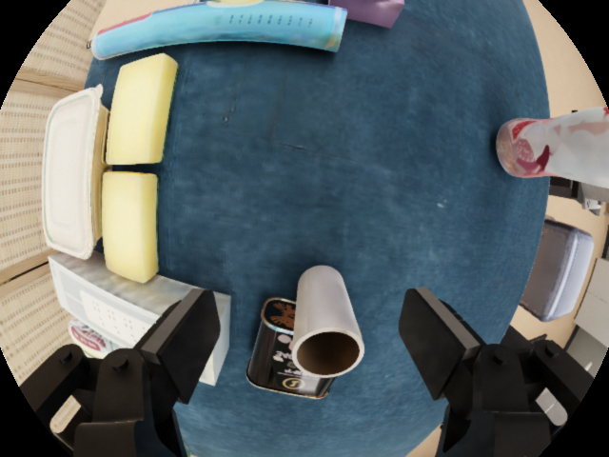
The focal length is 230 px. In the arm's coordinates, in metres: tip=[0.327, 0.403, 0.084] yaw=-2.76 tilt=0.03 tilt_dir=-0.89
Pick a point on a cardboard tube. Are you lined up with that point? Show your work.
Cardboard tube: pixel (341, 348)
Where the gripper would land: (307, 230)
Gap right in the picture: about 0.024 m
Gap up in the picture: about -0.073 m
Picture right, in the arm's axes = (cos(yaw), sin(yaw)) = (cos(-2.76), sin(-2.76)) = (-0.928, -0.372)
Picture up, in the arm's axes = (-sin(yaw), cos(yaw)) = (0.372, -0.928)
Move = gap right * picture right + gap up * picture up = 0.024 * (-0.928, -0.372) + (-0.073) * (0.372, -0.928) = (-0.049, 0.059) m
New position = tip + move = (0.327, 0.403) + (-0.049, 0.059) = (0.278, 0.462) m
Distance to move = sqrt((-0.049)^2 + 0.059^2) = 0.077 m
Lined up (within 0.02 m)? 0.077 >= 0.02, so no
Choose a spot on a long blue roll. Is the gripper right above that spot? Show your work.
Long blue roll: pixel (309, 19)
Where the gripper would land: (307, 230)
Gap right in the picture: about 0.001 m
Gap up in the picture: about 0.183 m
Picture right, in the arm's axes = (cos(yaw), sin(yaw)) = (cos(-2.76), sin(-2.76)) = (-0.928, -0.372)
Picture up, in the arm's axes = (-sin(yaw), cos(yaw)) = (0.372, -0.928)
Move = gap right * picture right + gap up * picture up = 0.001 * (-0.928, -0.372) + 0.183 * (0.372, -0.928) = (0.067, -0.170) m
New position = tip + move = (0.327, 0.403) + (0.067, -0.170) = (0.394, 0.233) m
Distance to move = sqrt(0.067^2 + (-0.170)^2) = 0.183 m
Lined up (within 0.02 m)? 0.183 >= 0.02, so no
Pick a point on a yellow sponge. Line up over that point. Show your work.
Yellow sponge: pixel (137, 100)
Where the gripper would land: (307, 230)
Gap right in the picture: about -0.158 m
Gap up in the picture: about 0.132 m
Picture right, in the arm's axes = (cos(yaw), sin(yaw)) = (cos(-2.76), sin(-2.76)) = (-0.928, -0.372)
Picture up, in the arm's axes = (-sin(yaw), cos(yaw)) = (0.372, -0.928)
Move = gap right * picture right + gap up * picture up = -0.158 * (-0.928, -0.372) + 0.132 * (0.372, -0.928) = (0.196, -0.064) m
New position = tip + move = (0.327, 0.403) + (0.196, -0.064) = (0.523, 0.339) m
Distance to move = sqrt(0.196^2 + (-0.064)^2) = 0.206 m
Already lined up (within 0.02 m)? 0.206 >= 0.02, so no
